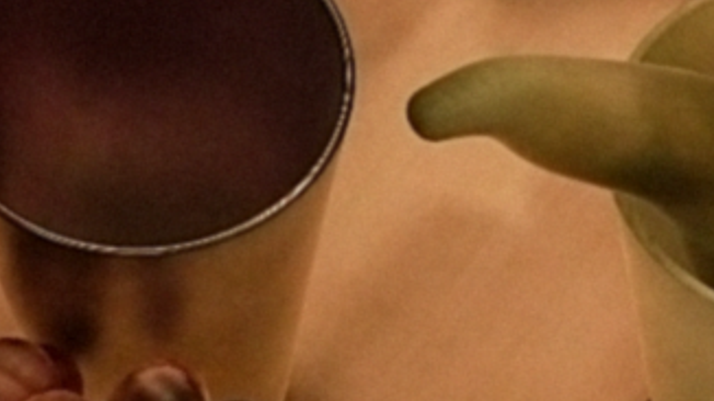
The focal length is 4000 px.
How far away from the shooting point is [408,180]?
0.823 meters

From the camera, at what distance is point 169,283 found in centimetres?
70.1

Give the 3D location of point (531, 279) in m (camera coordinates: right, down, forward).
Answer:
(0.035, 0.016, 0.810)

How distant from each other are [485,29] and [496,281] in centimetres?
6.3

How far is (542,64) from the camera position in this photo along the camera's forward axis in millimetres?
679

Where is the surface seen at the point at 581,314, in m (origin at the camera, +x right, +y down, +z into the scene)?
(0.045, 0.023, 0.806)

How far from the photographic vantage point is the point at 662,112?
0.696 meters

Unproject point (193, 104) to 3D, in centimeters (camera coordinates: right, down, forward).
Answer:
(-3.1, -1.8, 76.7)

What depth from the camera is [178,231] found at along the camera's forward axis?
0.797 metres

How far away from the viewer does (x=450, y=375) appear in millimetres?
798

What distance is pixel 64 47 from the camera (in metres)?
0.749

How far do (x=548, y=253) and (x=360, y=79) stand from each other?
5.7 centimetres

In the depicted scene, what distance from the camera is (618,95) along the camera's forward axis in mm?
690

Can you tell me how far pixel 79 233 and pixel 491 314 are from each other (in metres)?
0.085

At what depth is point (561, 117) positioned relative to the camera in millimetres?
681
